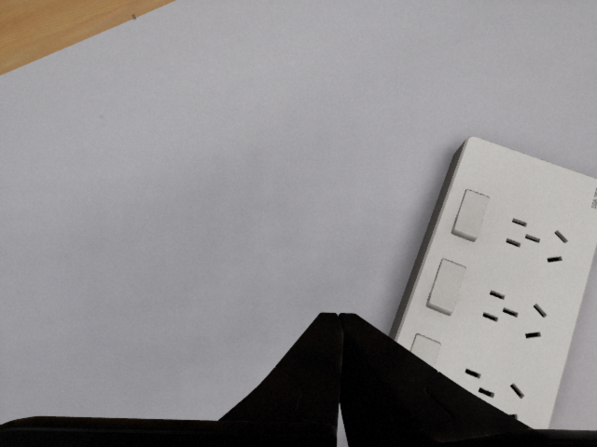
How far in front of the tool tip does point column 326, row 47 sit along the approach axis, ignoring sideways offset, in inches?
9.6 inches forward.
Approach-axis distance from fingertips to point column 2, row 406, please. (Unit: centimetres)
About 12.9 centimetres along the axis.
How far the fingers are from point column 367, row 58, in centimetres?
About 25.6 centimetres from point column 367, row 58.
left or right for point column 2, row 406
left
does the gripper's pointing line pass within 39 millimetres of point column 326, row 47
nope
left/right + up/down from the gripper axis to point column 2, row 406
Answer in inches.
Go 7.2 inches left and 4.7 inches down.
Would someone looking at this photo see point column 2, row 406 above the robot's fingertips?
Nope.
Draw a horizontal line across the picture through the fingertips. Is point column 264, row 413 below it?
Yep.
